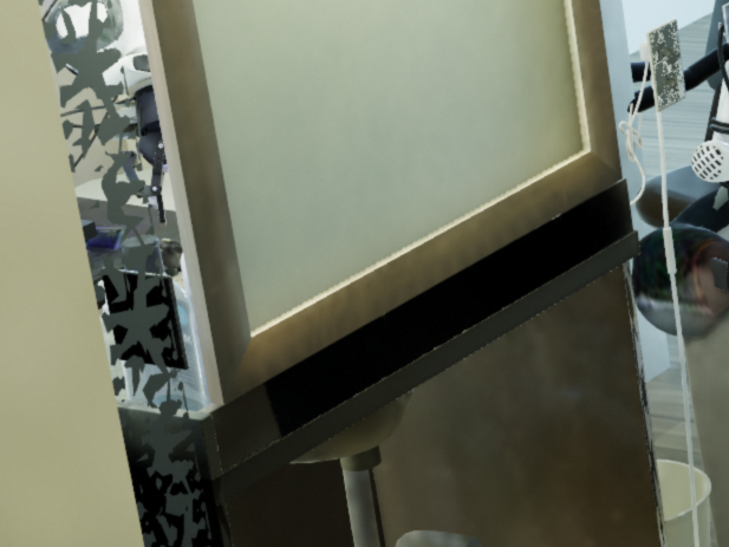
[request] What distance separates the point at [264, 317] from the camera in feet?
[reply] 12 feet
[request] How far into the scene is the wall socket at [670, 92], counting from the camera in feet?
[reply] 14 feet
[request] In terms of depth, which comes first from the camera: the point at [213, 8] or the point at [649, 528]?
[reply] The point at [213, 8]
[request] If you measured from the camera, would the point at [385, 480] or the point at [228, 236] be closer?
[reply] The point at [228, 236]
